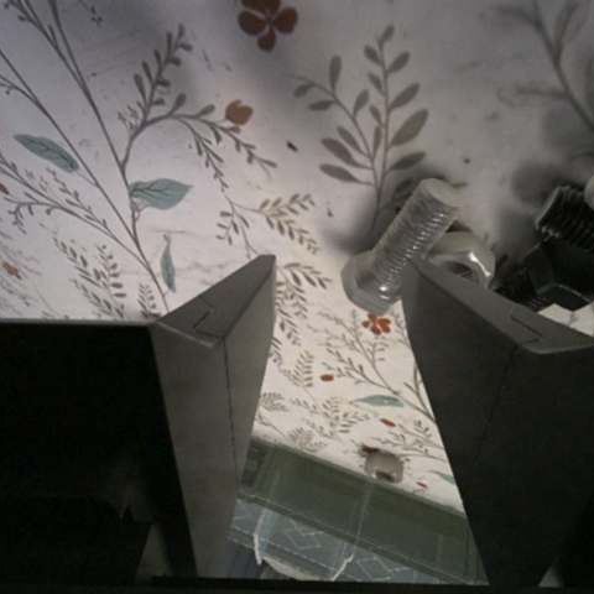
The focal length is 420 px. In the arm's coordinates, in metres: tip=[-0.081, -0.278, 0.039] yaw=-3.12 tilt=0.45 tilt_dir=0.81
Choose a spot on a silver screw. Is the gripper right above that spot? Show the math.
Silver screw: at (376, 272)
Going straight down, the gripper lands at: (377, 180)
Error right in the picture ≈ 0.007 m
Error up in the picture ≈ -0.024 m
Picture right, in the arm's axes = (cos(yaw), sin(yaw)) = (cos(-3.12), sin(-3.12)) = (-1.000, -0.022)
Picture up, in the arm's axes = (-sin(yaw), cos(yaw)) = (0.022, -1.000)
Move = error right × picture right + error up × picture up = 0.007 × (-1.000, -0.022) + (-0.024) × (0.022, -1.000) = (-0.008, 0.024) m
Target = tip + move = (-0.081, -0.278) + (-0.008, 0.024) = (-0.089, -0.254) m
Length of the move = √((-0.008)² + 0.024²) = 0.025 m
Lined up (within 0.02 m)? 0.025 ≥ 0.02, so no
